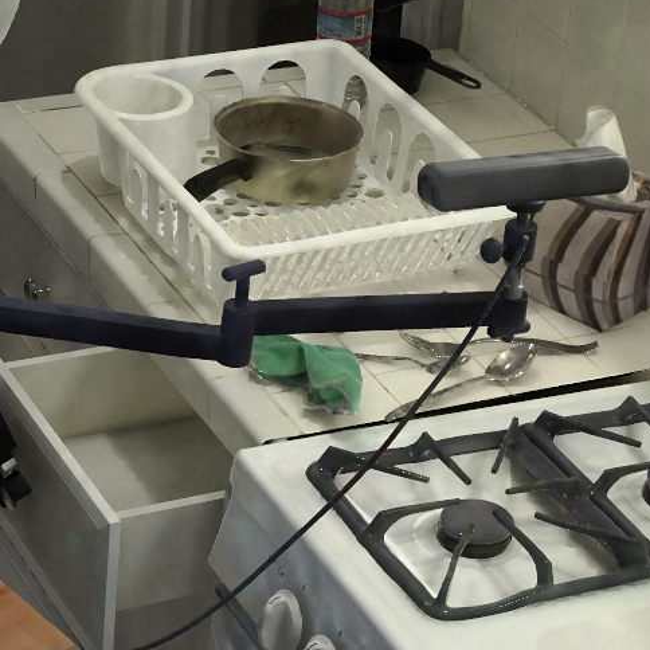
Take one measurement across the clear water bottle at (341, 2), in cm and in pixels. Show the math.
Actual span: about 6.3 cm
Edges: (318, 1), (373, 5)
Span in the image = sqrt((373 - 318)^2 + (5 - 1)^2) = 55 px
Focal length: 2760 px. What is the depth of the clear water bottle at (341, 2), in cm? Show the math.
Depth = focal length * actual span / span in the image = 2760 * 6.3 / 55 = 316.1 cm
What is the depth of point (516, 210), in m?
2.06
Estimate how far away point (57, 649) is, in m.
2.29
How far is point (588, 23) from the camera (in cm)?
314.0
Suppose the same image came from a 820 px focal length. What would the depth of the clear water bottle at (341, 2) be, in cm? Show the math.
Depth = focal length * actual span / span in the image = 820 * 6.3 / 55 = 93.9 cm
